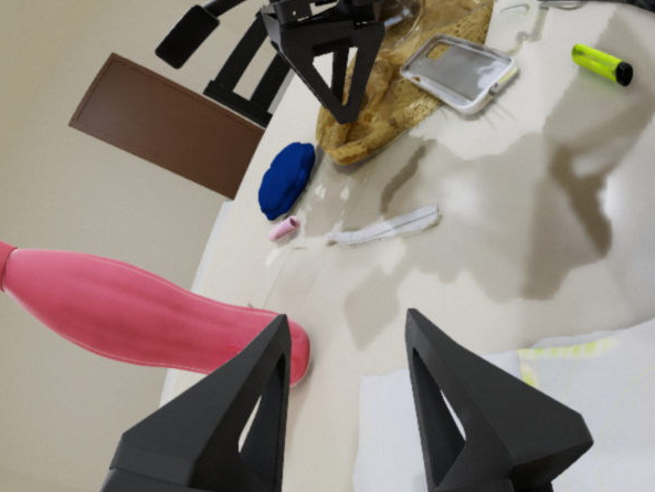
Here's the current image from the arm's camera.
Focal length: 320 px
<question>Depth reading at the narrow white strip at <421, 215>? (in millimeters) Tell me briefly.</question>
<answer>Close to 239 millimetres.</answer>
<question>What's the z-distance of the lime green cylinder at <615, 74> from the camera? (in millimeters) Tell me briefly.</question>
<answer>123 millimetres, roughly.</answer>
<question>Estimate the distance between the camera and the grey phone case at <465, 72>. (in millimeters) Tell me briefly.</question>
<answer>It's about 252 millimetres away.</answer>
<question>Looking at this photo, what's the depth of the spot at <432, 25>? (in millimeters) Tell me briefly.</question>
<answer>Somewhere near 329 millimetres.</answer>
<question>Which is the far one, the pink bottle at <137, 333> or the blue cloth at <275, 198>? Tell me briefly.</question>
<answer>That would be the blue cloth.</answer>
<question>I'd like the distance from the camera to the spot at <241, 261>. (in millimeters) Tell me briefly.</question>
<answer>It's roughly 513 millimetres from the lens.</answer>
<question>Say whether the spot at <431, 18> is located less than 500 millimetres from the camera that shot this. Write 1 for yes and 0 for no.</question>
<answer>1</answer>
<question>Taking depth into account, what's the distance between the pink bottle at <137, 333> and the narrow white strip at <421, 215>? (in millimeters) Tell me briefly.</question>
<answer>229 millimetres</answer>
